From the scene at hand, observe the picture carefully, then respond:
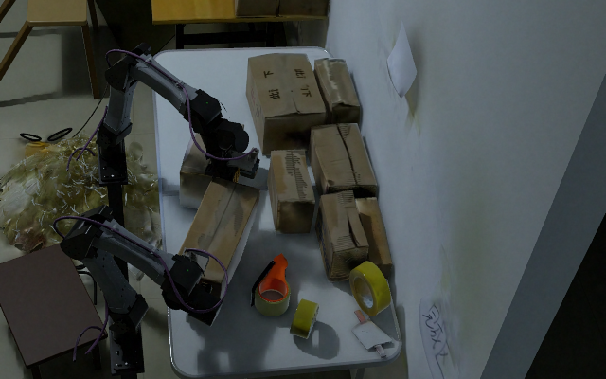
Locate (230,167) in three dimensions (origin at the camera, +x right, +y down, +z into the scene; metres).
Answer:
(-0.188, -0.058, 2.567)

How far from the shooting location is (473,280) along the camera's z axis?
198.0cm

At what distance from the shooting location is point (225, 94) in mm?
3093

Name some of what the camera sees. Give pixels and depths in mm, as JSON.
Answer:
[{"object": "yellow bag", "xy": [32, 149], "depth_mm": 3746}, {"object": "wooden stool", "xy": [58, 17], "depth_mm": 3701}, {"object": "large brown box", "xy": [283, 108], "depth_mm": 2841}]

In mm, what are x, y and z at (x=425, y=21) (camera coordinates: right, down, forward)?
(276, -378, 2226)

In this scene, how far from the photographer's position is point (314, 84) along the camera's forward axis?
2928mm

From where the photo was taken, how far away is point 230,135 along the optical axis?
2.47m

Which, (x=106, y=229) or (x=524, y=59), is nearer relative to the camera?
(x=524, y=59)

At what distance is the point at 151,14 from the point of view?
4.42m

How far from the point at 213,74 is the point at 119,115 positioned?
540 mm

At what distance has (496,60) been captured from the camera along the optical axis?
5.875ft

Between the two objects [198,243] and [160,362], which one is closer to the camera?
[198,243]

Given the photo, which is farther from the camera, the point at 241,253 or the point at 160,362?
the point at 160,362

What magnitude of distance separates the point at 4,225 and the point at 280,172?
4.311 ft

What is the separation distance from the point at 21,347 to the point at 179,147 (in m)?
0.78

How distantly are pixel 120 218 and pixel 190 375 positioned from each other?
78.9 cm

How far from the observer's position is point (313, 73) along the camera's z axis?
9.707 feet

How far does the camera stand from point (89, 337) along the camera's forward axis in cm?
303.5
